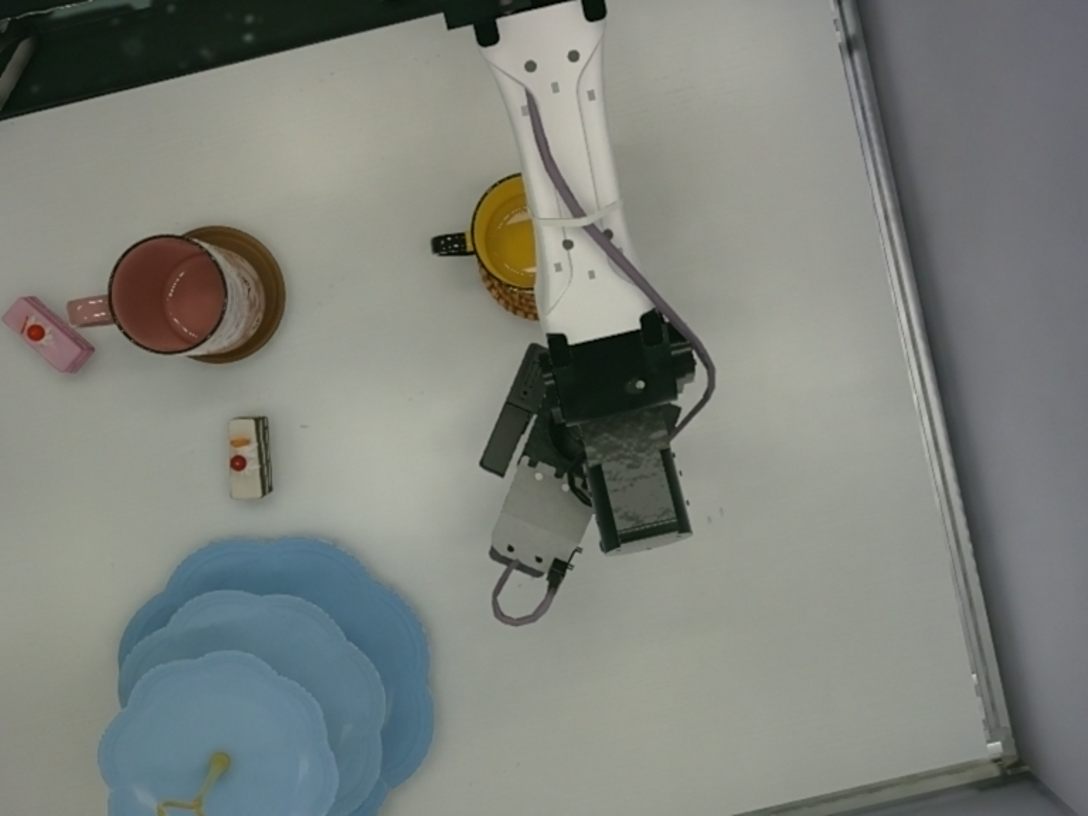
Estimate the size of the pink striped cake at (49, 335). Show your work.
Real size ~ 7.2 cm
Endpoints: (13, 303), (83, 365)
Size in pixels = sqrt((83 - 13)**2 + (365 - 303)**2) = 94 px
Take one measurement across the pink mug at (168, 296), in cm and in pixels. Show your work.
Real size ~ 8.8 cm
Endpoints: (150, 352), (187, 238)
Size in pixels = sqrt((187 - 150)**2 + (352 - 238)**2) = 120 px
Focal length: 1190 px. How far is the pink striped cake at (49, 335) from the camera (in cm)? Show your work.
Depth = focal length * real size / size in pixels = 1190 * 7.2 / 94 = 91.1 cm
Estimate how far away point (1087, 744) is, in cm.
87.5
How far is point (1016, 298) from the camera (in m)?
0.82
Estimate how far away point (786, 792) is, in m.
1.01
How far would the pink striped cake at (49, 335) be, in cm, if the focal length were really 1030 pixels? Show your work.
Depth = focal length * real size / size in pixels = 1030 * 7.2 / 94 = 78.9 cm
